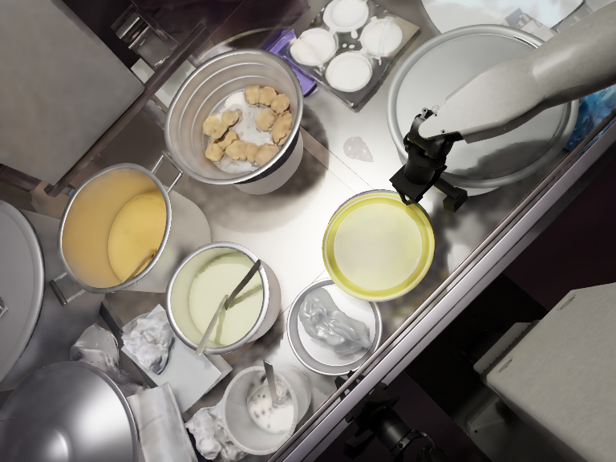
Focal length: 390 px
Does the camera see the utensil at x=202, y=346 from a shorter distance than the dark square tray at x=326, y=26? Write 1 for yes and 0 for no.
1
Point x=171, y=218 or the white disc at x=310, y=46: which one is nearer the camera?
That's point x=171, y=218.
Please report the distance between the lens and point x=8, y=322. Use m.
The camera is 0.917 meters from point x=8, y=322.
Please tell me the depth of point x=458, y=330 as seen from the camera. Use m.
1.385 meters from the camera.
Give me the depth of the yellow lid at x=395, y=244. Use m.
Depth: 0.879 meters.
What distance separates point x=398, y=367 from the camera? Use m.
Maybe 0.854 meters.
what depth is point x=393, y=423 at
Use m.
Its depth is about 0.687 meters.
